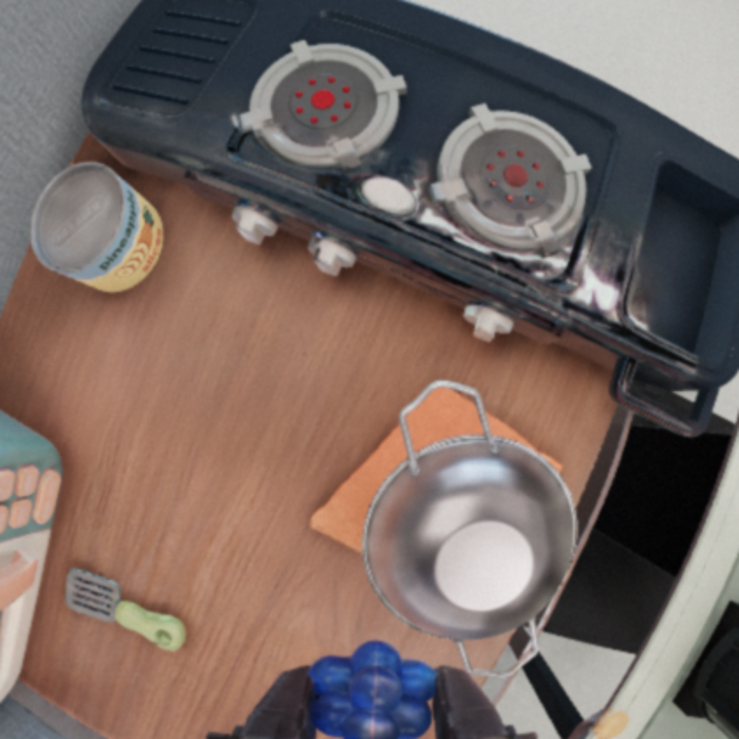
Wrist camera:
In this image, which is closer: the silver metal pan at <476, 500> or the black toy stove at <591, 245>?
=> The silver metal pan is closer.
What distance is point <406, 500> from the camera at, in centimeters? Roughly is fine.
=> Estimated at 19 cm.
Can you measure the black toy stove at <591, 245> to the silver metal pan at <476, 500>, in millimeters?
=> They're about 148 mm apart.
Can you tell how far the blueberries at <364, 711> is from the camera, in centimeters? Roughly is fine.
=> Roughly 13 cm.
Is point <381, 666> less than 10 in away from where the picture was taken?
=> Yep
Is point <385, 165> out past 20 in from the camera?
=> Nope
